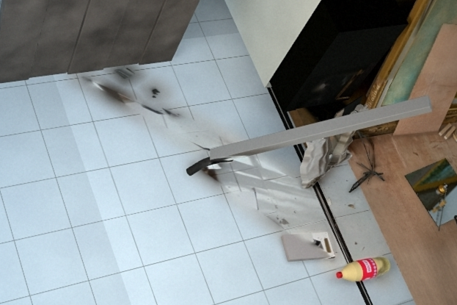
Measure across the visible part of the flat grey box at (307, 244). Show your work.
Physical size ≈ 14.4 cm
Endpoints: (306, 233), (309, 260)
Size in the image = sqrt((309 - 306)^2 + (260 - 233)^2) = 27 px
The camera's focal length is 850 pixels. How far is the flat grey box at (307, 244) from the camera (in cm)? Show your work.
Distance from the camera = focal length * physical size / size in the image = 850 * 14.4 / 27 = 453.3 cm
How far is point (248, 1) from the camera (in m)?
4.888
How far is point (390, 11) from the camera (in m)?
4.385
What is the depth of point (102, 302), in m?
3.844
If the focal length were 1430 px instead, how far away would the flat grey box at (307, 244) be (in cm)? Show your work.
Distance from the camera = focal length * physical size / size in the image = 1430 * 14.4 / 27 = 762.7 cm
